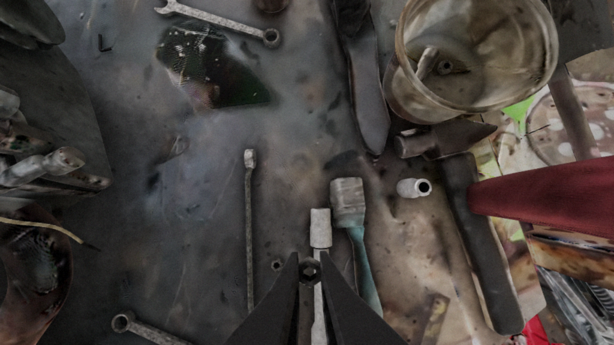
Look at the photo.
measured depth of pixel (66, 260) - 16.9 cm
depth order the silver socket extension at (323, 221) vs the silver wrench at (195, 14) - farther - the silver wrench
direct distance pixel (176, 220)–the teal handled paint brush at (339, 200) - 17.8 cm
depth at pixel (354, 20) - 21.7 cm
distance camera to the teal handled paint brush at (339, 200) - 21.9 cm
